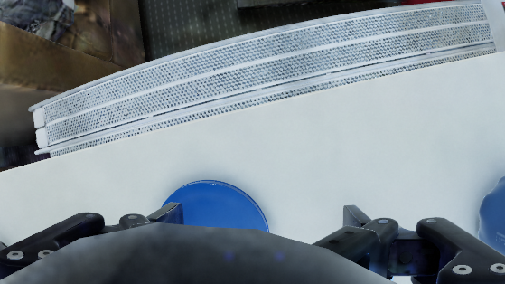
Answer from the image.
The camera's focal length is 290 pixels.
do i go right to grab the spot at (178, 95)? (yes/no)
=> no
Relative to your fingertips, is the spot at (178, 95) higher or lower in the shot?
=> higher
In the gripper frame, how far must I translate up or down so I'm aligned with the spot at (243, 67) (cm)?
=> up 13 cm
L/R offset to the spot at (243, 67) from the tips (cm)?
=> left 4 cm
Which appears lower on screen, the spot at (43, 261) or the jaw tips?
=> the spot at (43, 261)
